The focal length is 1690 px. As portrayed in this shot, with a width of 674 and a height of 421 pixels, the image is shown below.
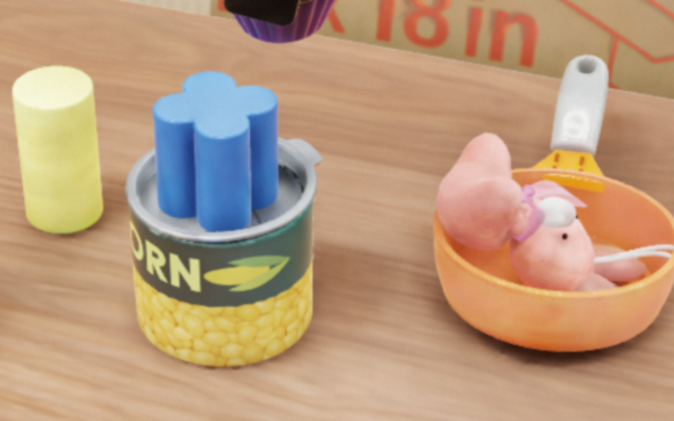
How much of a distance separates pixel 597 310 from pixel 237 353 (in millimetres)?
125

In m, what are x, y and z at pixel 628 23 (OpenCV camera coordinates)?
(0.131, -0.084, 0.762)

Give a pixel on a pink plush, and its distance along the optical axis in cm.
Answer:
(570, 261), 60.2 cm

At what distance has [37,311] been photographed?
617mm

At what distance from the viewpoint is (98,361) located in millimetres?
596

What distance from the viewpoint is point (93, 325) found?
611 millimetres

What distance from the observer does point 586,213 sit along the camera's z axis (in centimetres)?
65.1

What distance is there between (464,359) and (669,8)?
23.3 cm

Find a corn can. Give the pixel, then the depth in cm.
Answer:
(238, 304), 57.6 cm

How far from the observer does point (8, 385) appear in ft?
1.920

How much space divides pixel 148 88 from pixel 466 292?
0.694 ft

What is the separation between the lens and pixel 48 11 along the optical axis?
792 millimetres

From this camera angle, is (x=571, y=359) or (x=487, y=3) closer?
(x=571, y=359)

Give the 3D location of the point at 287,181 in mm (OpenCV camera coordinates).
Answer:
(-18, -10, 599)

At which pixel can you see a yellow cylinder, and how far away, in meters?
(67,102), 0.621 meters

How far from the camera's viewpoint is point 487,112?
72.9 cm

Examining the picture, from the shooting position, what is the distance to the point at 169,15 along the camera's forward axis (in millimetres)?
791

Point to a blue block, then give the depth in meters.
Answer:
[222, 152], 0.551 meters

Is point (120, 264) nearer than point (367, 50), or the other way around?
point (120, 264)

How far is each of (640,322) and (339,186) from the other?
14.7 cm

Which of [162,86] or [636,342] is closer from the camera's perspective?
[636,342]
